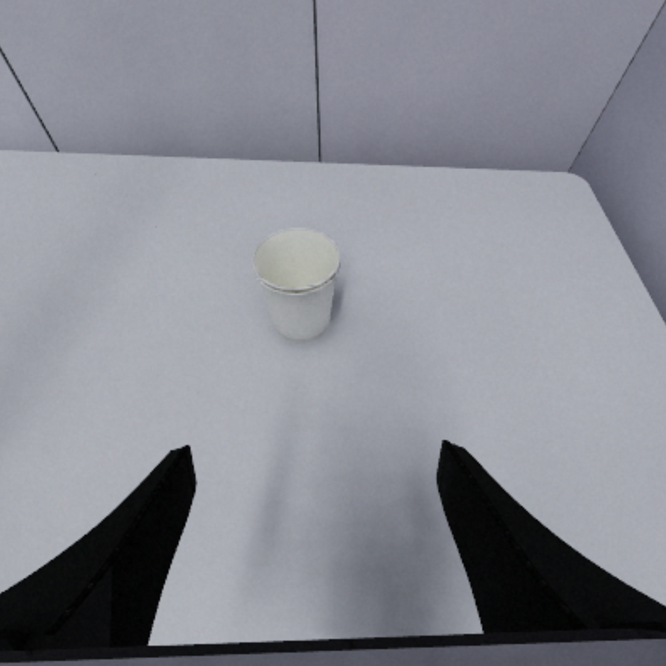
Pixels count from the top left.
Q1. To center the point at (86, 474) on the gripper's axis, what sideways and vertical motion is required, in cm? Leave out the unit. Positive means left and up.
A1. +17.9, -12.4

Q2. does the gripper need to shift right to line up with the white paper cup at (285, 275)
A2. No.

Q3. How far are the fingers' ends from the point at (447, 338), in cm? Leave out the unit.
A3. 26.1

Q4. Where along the depth axis is the white paper cup, counting from the camera, in cm? Leave out the unit.
A4. 36.9

